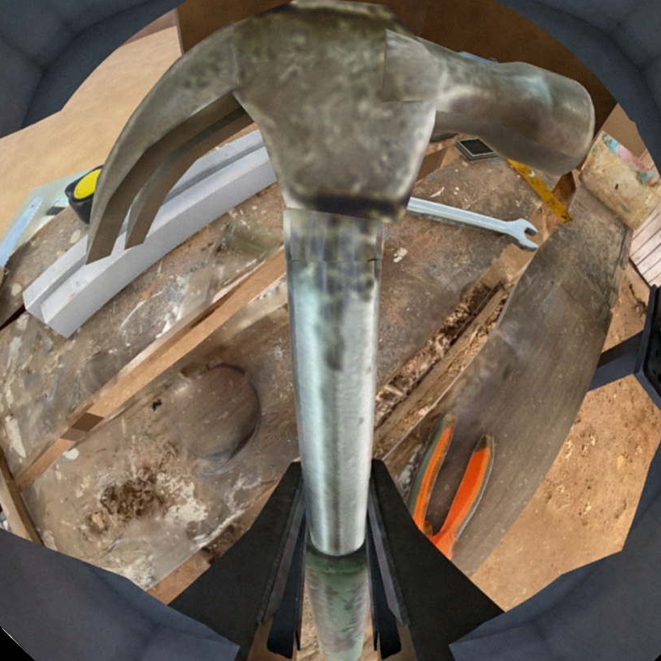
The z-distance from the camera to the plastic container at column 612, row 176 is 14.6 inches.
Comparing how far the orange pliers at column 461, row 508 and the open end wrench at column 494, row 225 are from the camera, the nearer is the orange pliers.
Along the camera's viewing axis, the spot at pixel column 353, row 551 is 3.6 inches out.
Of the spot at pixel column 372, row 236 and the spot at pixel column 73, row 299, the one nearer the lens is the spot at pixel column 372, row 236.
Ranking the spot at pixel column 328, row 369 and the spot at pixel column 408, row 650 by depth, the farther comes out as the spot at pixel column 328, row 369.
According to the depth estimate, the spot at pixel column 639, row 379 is 11.1 inches from the camera.
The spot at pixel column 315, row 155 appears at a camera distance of 2.0 inches.
